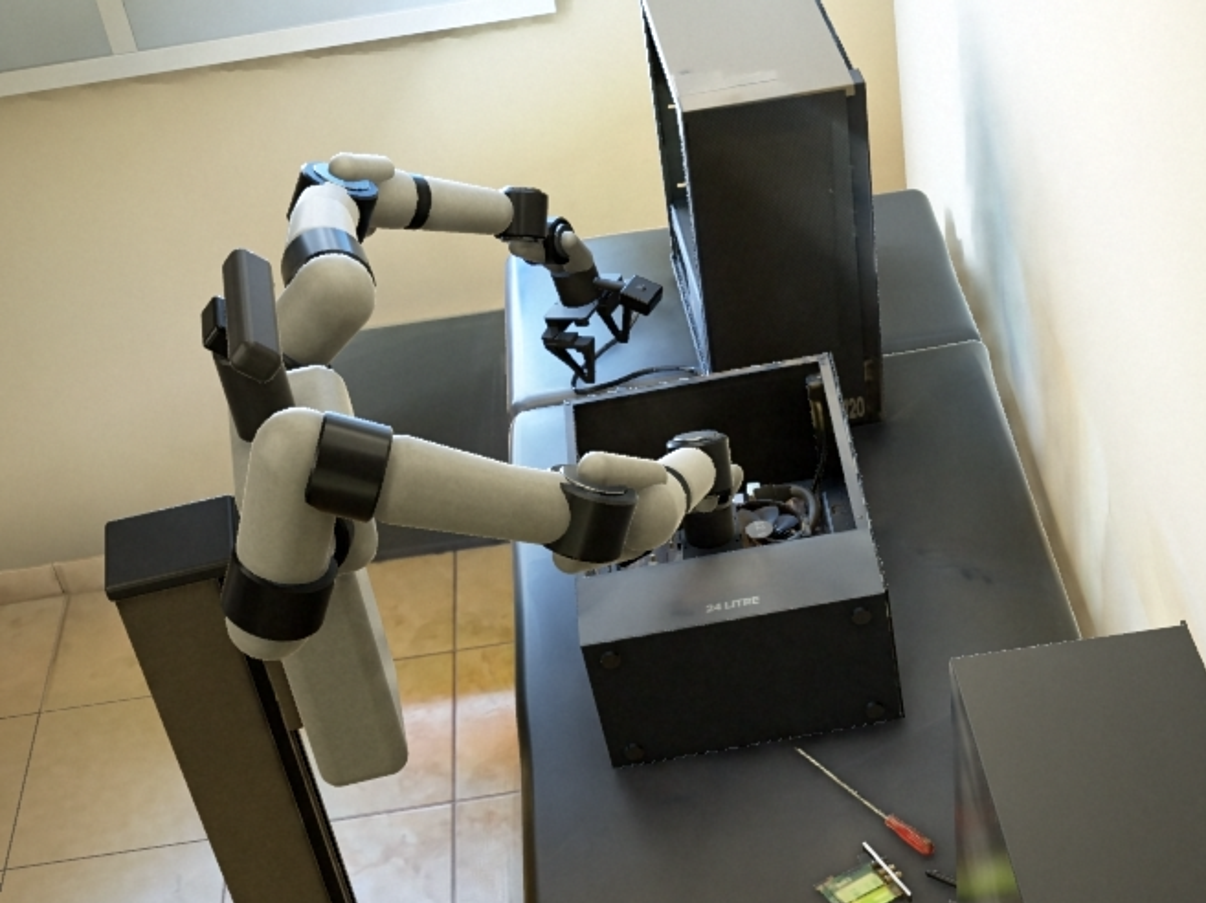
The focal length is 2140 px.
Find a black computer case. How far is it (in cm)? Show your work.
Position in the image: (808, 599)
Edges: (576, 587), (875, 534)
Apparent size = √((875 - 576)² + (587 - 534)²) = 304 px
Physical size ≈ 31.8 cm
Distance = focal length · physical size / apparent size = 2140 · 31.8 / 304 = 223.9 cm
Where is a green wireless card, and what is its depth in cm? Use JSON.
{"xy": [858, 889], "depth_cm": 212.1}
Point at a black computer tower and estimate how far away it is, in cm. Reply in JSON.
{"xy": [1144, 773], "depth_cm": 163.2}
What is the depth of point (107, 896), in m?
3.423
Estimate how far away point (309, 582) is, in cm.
191.4
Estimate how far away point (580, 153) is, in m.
3.561
